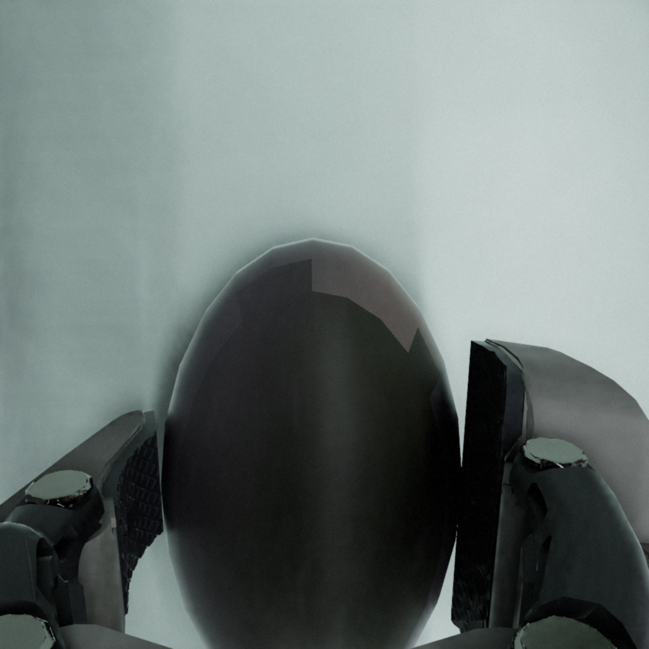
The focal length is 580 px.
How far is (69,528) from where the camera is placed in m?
0.068

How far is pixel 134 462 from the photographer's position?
0.101 metres

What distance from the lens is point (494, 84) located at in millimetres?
137

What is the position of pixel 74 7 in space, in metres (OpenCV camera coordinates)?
(-0.058, -0.073, 0.135)

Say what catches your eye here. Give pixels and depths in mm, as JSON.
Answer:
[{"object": "black oval dome", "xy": [323, 362], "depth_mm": 98}]

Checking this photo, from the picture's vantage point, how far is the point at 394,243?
0.139 m

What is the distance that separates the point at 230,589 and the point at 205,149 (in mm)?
95

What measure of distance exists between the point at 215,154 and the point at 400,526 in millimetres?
92

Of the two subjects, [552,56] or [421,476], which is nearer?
[421,476]

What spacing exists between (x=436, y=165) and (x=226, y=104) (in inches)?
2.03

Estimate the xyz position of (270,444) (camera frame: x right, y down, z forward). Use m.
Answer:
(-0.009, 0.020, 0.095)

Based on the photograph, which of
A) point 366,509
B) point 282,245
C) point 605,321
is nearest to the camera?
point 366,509

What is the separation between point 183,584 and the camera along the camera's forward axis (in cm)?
10.9

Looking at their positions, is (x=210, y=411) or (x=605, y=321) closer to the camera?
(x=210, y=411)

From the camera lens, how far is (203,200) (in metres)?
0.138

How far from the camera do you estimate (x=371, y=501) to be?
0.315ft

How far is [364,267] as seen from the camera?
111 millimetres

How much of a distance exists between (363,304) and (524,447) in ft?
0.133
